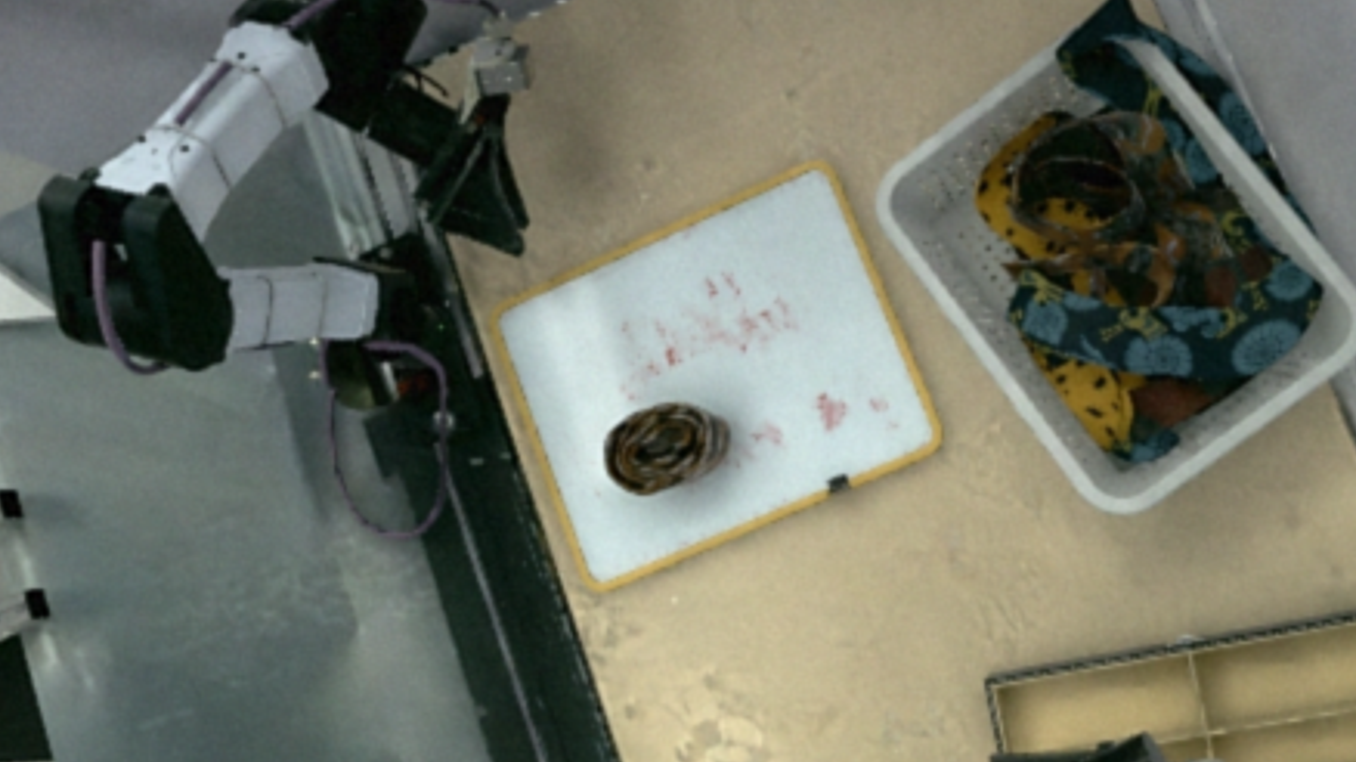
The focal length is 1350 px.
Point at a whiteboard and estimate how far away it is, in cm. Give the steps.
Location: (654, 311)
Edge pixels: (536, 449), (889, 300)
Size in pixels = √((889 - 536)² + (449 - 300)²) = 383 px
Actual size ≈ 35.7 cm
Distance = focal length · actual size / size in pixels = 1350 · 35.7 / 383 = 125.8 cm
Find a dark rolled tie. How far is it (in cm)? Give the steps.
Location: (701, 429)
Edge pixels: (603, 467), (730, 425)
Size in pixels = √((730 - 603)² + (467 - 425)²) = 134 px
Actual size ≈ 11.5 cm
Distance = focal length · actual size / size in pixels = 1350 · 11.5 / 134 = 115.9 cm
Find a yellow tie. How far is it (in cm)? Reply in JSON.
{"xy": [1106, 407], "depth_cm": 111.5}
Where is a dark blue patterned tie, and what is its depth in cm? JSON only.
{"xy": [1236, 342], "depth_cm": 107.8}
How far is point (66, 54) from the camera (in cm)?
113.2
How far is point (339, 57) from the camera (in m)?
1.018
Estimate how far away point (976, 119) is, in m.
1.120
